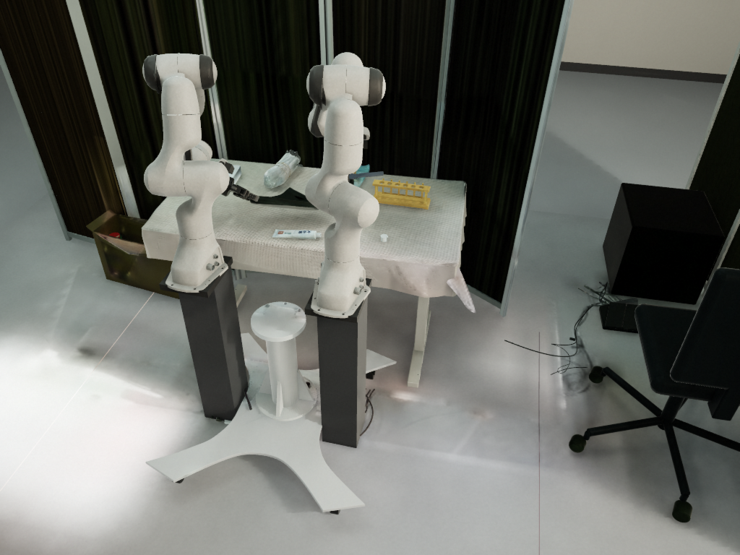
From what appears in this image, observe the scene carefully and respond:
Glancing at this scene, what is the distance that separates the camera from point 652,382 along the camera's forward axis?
210.0 centimetres

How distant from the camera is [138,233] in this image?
3.254 metres

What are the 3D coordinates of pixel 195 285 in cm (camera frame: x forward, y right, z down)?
(203.7, -57.0, 2.7)

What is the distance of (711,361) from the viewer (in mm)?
1909

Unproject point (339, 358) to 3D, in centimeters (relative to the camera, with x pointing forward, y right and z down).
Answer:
(216.8, -10.7, 28.0)

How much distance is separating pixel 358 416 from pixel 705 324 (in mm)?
1222

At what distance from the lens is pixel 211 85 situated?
1.936 m

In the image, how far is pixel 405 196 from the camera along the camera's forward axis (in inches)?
100.30

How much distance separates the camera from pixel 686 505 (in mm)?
2211

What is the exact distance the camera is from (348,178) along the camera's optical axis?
2345mm

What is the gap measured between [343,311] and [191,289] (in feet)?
1.660

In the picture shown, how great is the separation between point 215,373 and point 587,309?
186.3 centimetres

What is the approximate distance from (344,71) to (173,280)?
88.5 cm

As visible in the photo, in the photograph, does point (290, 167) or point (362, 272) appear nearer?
point (362, 272)

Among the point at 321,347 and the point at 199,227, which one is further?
the point at 321,347

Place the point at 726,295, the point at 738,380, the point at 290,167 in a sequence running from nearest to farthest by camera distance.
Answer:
the point at 726,295, the point at 738,380, the point at 290,167

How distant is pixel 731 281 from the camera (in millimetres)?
1732
